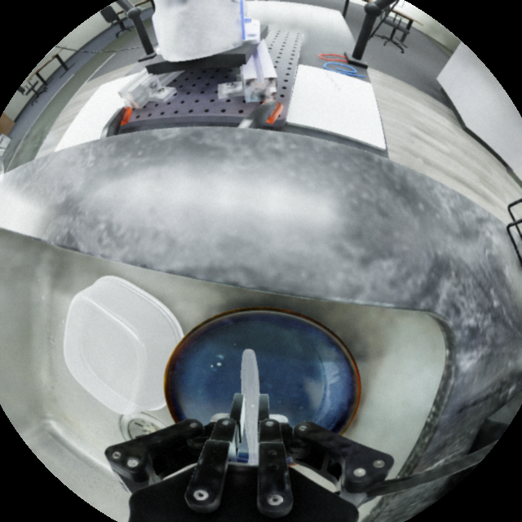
Going 1cm along the direction the fingers point: short of the clear plastic container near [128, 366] still?
yep

need to line up on the clear plastic container, how much each way
Measure in centimetres.
left 12.6cm, up 0.8cm

